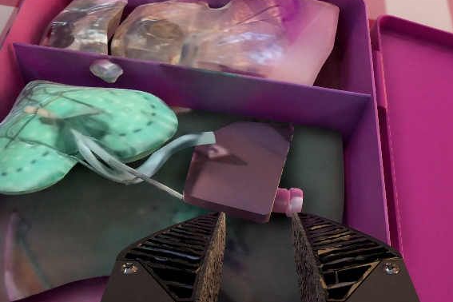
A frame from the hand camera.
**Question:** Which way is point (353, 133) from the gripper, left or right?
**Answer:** right

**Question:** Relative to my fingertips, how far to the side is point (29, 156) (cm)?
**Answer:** left 8.6

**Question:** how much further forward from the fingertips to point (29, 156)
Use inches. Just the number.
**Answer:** 0.4

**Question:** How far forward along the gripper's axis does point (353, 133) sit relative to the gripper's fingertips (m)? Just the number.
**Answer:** 0.084

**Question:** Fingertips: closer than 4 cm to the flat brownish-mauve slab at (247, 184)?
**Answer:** Yes

